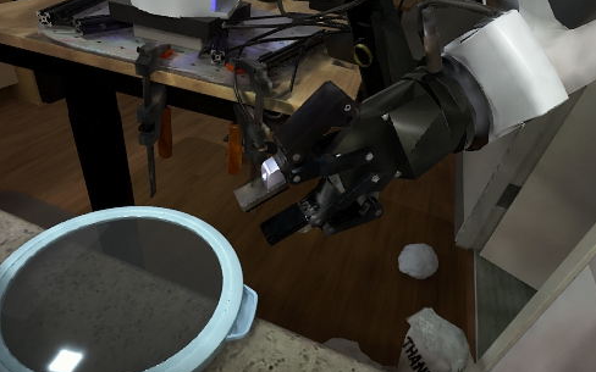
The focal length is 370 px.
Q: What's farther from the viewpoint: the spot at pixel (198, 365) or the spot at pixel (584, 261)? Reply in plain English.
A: In this photo, of the spot at pixel (198, 365) and the spot at pixel (584, 261), the more distant one is the spot at pixel (584, 261).
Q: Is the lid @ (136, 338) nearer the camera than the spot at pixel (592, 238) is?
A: Yes
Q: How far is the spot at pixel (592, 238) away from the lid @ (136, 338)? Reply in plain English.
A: Taking depth into account, the spot at pixel (592, 238) and the lid @ (136, 338) are 0.627 metres apart.
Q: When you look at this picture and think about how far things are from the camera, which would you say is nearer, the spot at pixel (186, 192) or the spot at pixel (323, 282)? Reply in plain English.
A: Of the two, the spot at pixel (186, 192) and the spot at pixel (323, 282), the one nearest the camera is the spot at pixel (323, 282).
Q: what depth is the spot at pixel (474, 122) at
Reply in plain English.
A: In this image, the depth of the spot at pixel (474, 122) is roughly 0.278 metres.
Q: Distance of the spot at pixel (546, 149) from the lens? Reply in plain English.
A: The distance from the camera to the spot at pixel (546, 149) comes out to 1.406 metres.
